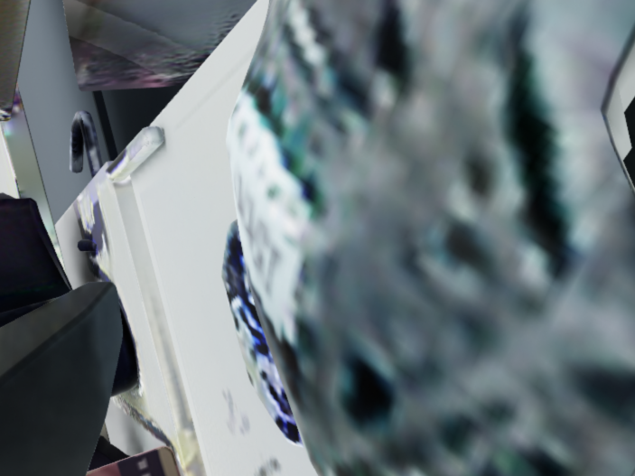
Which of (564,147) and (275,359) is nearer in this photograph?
(564,147)

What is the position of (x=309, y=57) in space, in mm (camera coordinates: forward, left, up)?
(88, 1, 24)

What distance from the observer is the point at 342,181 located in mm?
84

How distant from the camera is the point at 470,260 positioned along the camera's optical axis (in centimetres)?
7.5

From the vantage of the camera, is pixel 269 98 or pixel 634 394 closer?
pixel 634 394

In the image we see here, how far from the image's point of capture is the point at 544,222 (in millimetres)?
69

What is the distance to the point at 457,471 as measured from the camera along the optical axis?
8.8cm

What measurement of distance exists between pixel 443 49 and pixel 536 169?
1.7cm

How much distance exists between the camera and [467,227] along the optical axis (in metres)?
0.074

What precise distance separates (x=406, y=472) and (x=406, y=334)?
0.079 ft

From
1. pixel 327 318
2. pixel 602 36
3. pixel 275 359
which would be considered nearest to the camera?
pixel 602 36

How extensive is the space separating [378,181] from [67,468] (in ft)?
0.178

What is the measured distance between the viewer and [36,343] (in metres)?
0.080

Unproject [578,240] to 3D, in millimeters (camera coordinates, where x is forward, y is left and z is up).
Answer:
(67, -26, 0)

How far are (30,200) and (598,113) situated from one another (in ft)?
1.636

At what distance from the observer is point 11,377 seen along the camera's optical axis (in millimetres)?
72

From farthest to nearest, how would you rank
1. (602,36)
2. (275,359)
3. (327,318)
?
1. (275,359)
2. (327,318)
3. (602,36)

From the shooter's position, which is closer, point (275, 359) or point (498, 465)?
point (498, 465)

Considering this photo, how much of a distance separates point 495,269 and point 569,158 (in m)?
0.014

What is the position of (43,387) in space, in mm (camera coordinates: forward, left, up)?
(79, 32, -18)

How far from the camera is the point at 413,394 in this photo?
0.086m

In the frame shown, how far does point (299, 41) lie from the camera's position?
0.295 ft

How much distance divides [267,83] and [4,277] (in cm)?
46.2
